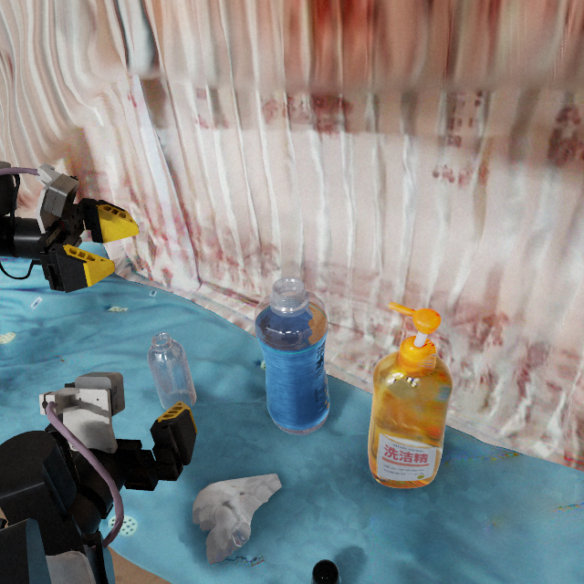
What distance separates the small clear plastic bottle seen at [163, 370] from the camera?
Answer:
Depth: 74.9 cm.
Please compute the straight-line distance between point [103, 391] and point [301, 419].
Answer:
About 28.3 cm.
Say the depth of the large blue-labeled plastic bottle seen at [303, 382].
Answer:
The large blue-labeled plastic bottle seen at [303, 382] sits about 69.3 cm away.
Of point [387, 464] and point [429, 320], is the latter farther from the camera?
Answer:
No.
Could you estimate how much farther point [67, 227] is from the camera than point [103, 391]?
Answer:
21.1 cm more distance.
